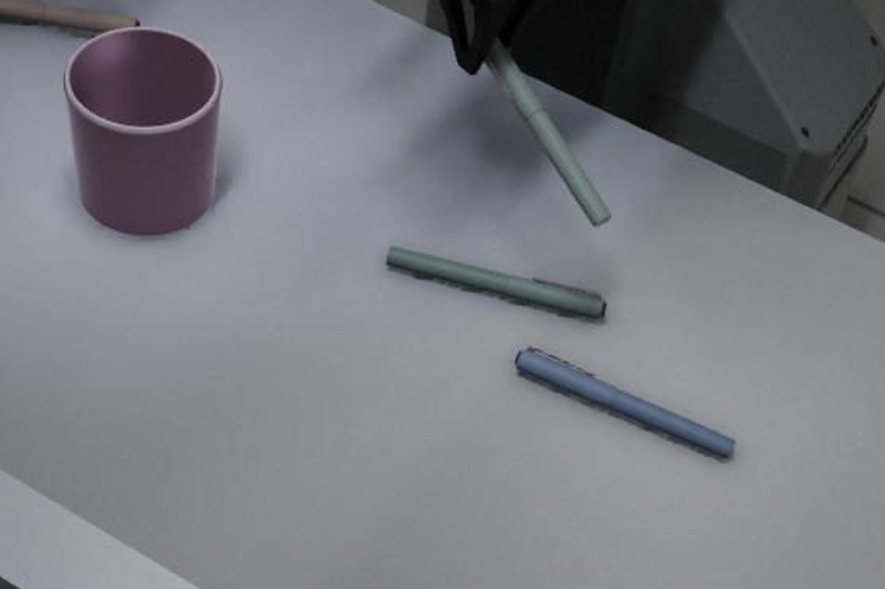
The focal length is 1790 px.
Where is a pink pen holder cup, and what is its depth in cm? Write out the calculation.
Position in the image: (166, 161)
Edges: (143, 27), (143, 235)
Apparent span = 235 - 27 = 208 px
Real span: about 12.6 cm
Depth = focal length * real span / apparent span = 1790 * 12.6 / 208 = 108.4 cm
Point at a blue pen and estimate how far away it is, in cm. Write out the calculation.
Position in the image: (704, 436)
Edges: (611, 398), (731, 449)
Apparent span = sqrt((731 - 611)^2 + (449 - 398)^2) = 130 px
Real span: about 7.7 cm
Depth = focal length * real span / apparent span = 1790 * 7.7 / 130 = 106.0 cm
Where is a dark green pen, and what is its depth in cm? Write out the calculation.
Position in the image: (398, 257)
Edges: (387, 255), (506, 285)
Apparent span = sqrt((506 - 387)^2 + (285 - 255)^2) = 123 px
Real span: about 7.6 cm
Depth = focal length * real span / apparent span = 1790 * 7.6 / 123 = 110.6 cm
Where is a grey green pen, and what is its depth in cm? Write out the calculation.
Position in the image: (543, 131)
Edges: (533, 113), (604, 224)
Apparent span = sqrt((604 - 533)^2 + (224 - 113)^2) = 132 px
Real span: about 7.9 cm
Depth = focal length * real span / apparent span = 1790 * 7.9 / 132 = 107.1 cm
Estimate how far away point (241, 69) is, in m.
1.213
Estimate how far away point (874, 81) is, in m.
1.905
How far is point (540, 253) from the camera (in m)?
1.142
